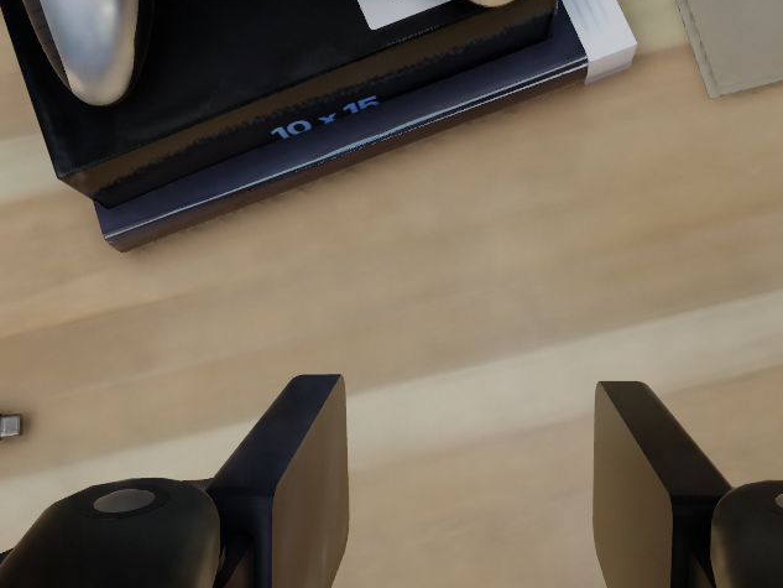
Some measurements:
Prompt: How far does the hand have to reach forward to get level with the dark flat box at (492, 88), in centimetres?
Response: To be level with the dark flat box at (492, 88), the gripper must still advance 21.2 centimeters.

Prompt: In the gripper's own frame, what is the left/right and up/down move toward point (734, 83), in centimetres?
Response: The sideways and vertical offset from the gripper's axis to point (734, 83) is 10.0 centimeters right and 6.8 centimeters up.

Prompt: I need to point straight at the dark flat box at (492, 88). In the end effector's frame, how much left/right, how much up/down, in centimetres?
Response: To line the gripper up with the dark flat box at (492, 88) in its own frame, it should move 0.7 centimeters right and 6.5 centimeters up.

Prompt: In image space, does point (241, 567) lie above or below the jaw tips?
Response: Point (241, 567) appears below the jaw tips in the 2D image.

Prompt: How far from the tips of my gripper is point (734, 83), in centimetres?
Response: Measured at the fingertips, my distance to point (734, 83) is 25.5 centimeters.

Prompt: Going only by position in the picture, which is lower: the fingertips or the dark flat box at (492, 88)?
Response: The fingertips are lower in the picture.

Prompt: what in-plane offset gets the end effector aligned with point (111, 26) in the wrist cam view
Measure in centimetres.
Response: Pointing the fingers straight at point (111, 26) calls for a shift of 10.3 centimeters left and 7.6 centimeters up.

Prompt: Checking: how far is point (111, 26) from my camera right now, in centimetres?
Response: Along the camera's viewing axis, point (111, 26) is 23.4 centimeters out.

